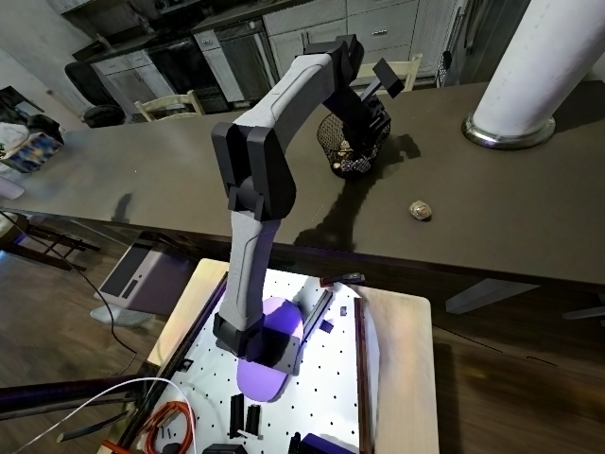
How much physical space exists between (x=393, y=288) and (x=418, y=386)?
896mm

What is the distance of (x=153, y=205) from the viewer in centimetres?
68.4

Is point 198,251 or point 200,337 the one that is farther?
point 198,251

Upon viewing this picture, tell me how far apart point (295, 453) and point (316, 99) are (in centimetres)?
54.0

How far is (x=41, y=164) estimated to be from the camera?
1139 millimetres

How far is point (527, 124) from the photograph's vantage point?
0.433 metres

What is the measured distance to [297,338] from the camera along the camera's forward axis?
1.420ft

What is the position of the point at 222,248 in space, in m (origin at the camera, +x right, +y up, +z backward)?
(-0.687, -0.183, -1.678)

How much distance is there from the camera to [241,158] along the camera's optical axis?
26.9cm

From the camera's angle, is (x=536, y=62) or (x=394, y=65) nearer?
(x=536, y=62)

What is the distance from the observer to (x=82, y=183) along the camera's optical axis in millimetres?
897

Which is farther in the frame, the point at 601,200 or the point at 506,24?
the point at 506,24

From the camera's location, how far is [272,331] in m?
0.451

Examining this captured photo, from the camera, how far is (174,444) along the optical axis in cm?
39.0

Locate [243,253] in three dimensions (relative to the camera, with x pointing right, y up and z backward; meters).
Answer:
(-0.090, -0.041, -0.298)

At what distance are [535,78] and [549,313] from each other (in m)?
1.236

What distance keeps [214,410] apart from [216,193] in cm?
56.0
